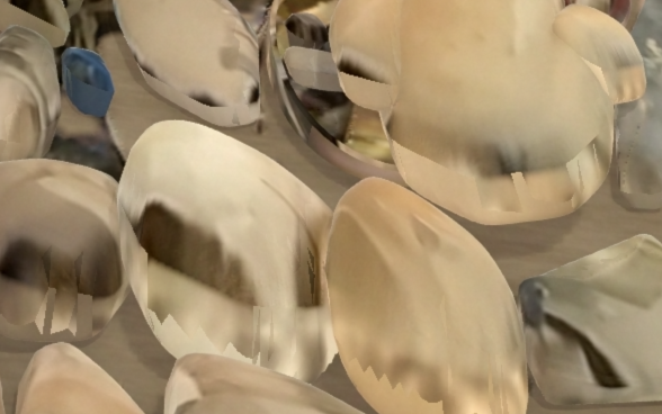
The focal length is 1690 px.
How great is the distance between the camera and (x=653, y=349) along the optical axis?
0.984 m

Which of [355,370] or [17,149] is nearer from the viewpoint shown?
[355,370]

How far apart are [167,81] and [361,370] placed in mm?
271

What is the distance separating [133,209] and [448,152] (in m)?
0.188

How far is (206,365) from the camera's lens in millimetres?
893

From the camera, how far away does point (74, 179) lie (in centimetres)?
100.5

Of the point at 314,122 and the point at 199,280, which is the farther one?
the point at 314,122

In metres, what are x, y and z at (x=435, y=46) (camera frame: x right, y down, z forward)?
(0.065, -0.100, 1.052)

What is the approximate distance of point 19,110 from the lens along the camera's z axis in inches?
40.22

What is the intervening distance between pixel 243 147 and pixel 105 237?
3.83 inches

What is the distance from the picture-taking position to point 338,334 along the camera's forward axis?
93.2 centimetres

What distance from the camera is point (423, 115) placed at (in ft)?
3.327

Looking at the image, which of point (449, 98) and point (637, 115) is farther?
point (637, 115)

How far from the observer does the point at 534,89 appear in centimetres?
102.4

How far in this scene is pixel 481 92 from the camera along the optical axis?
3.349 ft

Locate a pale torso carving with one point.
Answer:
[493,81]

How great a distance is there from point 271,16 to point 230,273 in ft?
0.826

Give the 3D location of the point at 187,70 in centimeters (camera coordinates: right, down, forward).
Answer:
(-9.2, -8.8, 109.8)
